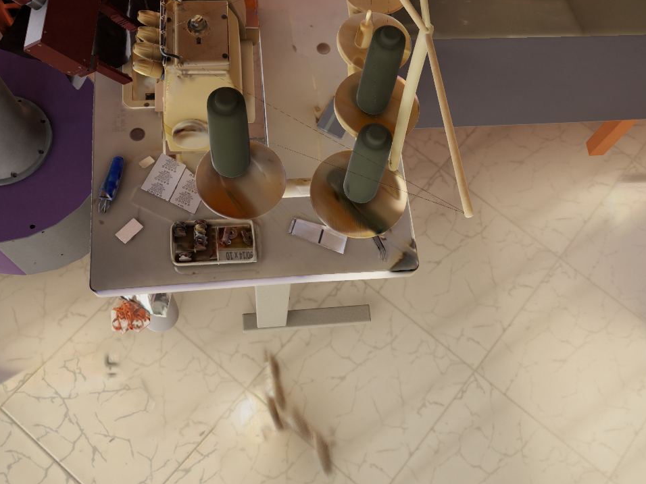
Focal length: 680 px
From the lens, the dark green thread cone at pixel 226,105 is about 3 feet away.
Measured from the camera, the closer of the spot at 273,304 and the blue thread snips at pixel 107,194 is the blue thread snips at pixel 107,194.
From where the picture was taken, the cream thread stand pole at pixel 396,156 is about 3 feet away.
